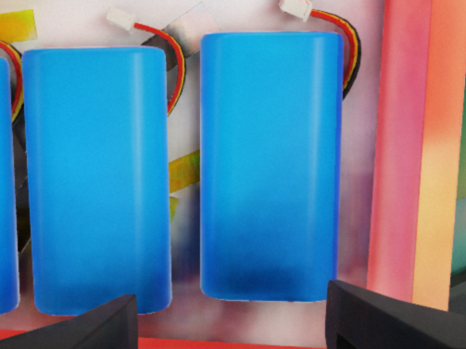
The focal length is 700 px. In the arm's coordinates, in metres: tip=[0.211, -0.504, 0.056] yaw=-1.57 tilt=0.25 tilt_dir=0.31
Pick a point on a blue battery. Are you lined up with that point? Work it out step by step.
Blue battery: at (81, 221)
Going straight down, the gripper lands at: (235, 293)
Gap right in the picture ≈ -0.038 m
Gap up in the picture ≈ 0.019 m
Picture right, in the arm's axes = (cos(yaw), sin(yaw)) = (cos(-1.57), sin(-1.57)) = (0.001, -1.000)
Picture up, in the arm's axes = (-sin(yaw), cos(yaw)) = (1.000, 0.001)
Move = gap right × picture right + gap up × picture up = -0.038 × (0.001, -1.000) + 0.019 × (1.000, 0.001) = (0.019, 0.038) m
New position = tip + move = (0.211, -0.504) + (0.019, 0.038) = (0.230, -0.466) m
Distance to move = √(0.019² + 0.038²) = 0.042 m
Lined up (within 0.02 m)? 0.042 ≥ 0.02, so no
